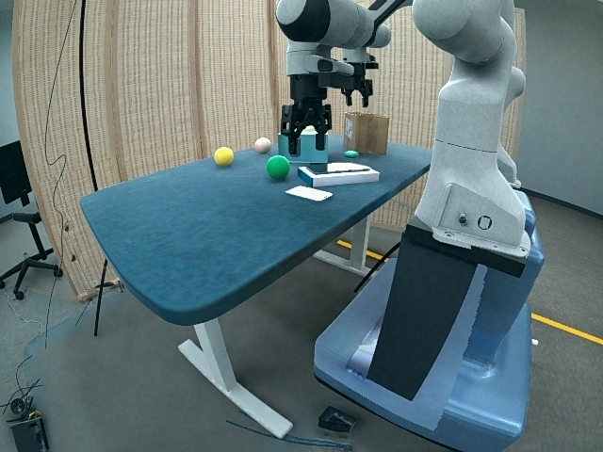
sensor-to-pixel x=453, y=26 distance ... 238 millimeters.
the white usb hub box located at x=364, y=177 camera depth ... 691 millimeters.
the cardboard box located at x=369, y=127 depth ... 978 millimeters.
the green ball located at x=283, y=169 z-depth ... 680 millimeters.
